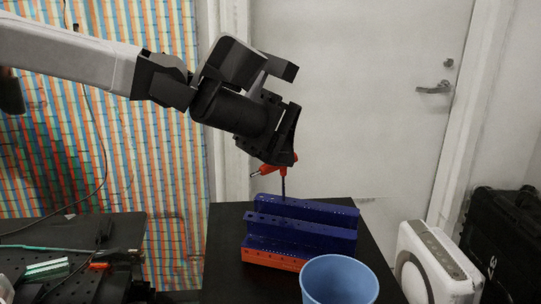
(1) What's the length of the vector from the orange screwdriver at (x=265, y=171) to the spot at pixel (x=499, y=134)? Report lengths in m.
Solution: The vector from the orange screwdriver at (x=265, y=171) to the spot at pixel (x=499, y=134) has a length of 1.38 m.
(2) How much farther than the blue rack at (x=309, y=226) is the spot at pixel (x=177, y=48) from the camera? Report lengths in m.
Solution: In this image, the spot at pixel (x=177, y=48) is behind the blue rack at (x=309, y=226) by roughly 0.67 m.
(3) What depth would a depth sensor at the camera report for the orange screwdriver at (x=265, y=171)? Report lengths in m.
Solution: From the lens, the orange screwdriver at (x=265, y=171) is about 0.63 m away.
